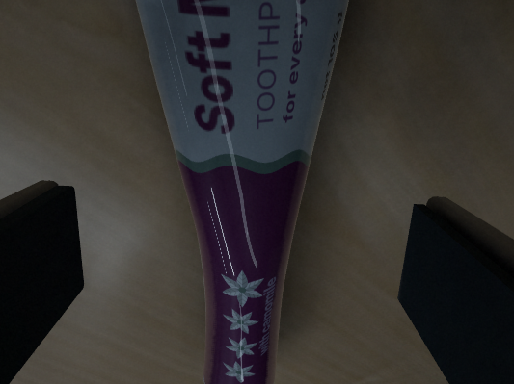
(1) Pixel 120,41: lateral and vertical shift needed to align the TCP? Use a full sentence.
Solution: The planar move that aligns the end effector with pixel 120,41 is 2.8 cm to the left and 3.8 cm up.
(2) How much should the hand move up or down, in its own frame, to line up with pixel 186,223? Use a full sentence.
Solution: The up/down offset of pixel 186,223 from the tool axis, in gripper coordinates, is 1.6 cm down.
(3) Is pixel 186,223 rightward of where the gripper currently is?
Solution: Nope
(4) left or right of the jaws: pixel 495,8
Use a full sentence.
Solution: Aligning the TCP with pixel 495,8 requires a shift to the right.
